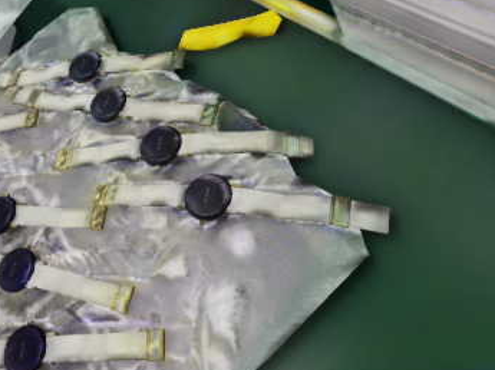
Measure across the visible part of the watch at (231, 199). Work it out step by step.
Real span ≈ 21.2 cm
Opposite edges: (94, 193), (388, 207)
Span in the image = √((388 − 94)² + (207 − 193)²) = 294 px
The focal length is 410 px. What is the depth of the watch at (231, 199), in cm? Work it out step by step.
Distance from the camera = focal length × real span ÷ span in the image = 410 × 21.2 ÷ 294 = 29.6 cm
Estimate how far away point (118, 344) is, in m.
0.27
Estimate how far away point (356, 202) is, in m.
0.26
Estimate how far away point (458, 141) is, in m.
0.27
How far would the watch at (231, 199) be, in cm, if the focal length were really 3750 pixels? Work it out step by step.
Distance from the camera = focal length × real span ÷ span in the image = 3750 × 21.2 ÷ 294 = 270.4 cm
